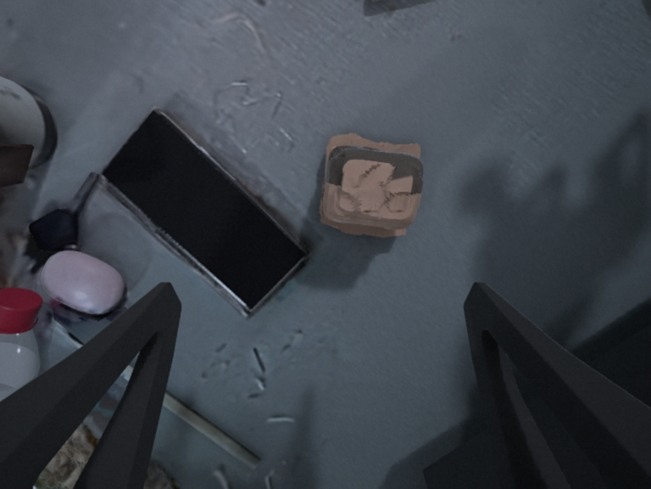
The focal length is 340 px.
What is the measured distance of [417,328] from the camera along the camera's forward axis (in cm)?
29.7

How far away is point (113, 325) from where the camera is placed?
0.290ft

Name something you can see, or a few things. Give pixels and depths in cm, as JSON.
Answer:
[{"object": "tan carved block", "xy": [353, 191], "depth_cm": 19.1}, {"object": "thin stick", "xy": [244, 452], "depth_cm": 32.1}, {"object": "black smartphone", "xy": [219, 222], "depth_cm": 27.5}]

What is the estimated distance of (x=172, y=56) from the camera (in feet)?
0.860

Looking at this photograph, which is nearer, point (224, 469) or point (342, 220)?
point (342, 220)

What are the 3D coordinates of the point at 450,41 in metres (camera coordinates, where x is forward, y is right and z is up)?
(0.253, 0.093, 0.152)

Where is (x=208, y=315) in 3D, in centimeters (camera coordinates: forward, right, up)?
(30.2, -10.4, -6.3)

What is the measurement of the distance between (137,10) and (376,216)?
9.62 inches

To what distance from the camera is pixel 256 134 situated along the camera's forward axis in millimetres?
271

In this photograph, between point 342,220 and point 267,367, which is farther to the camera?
point 267,367

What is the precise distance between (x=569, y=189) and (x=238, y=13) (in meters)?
0.291

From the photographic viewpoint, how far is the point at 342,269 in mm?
289

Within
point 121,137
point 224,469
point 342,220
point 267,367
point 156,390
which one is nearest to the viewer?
point 156,390

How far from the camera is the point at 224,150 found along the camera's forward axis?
0.274m

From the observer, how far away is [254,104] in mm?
267

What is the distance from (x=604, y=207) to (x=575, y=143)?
5.8cm

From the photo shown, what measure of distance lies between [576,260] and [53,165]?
44.2cm

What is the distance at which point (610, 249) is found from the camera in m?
0.277
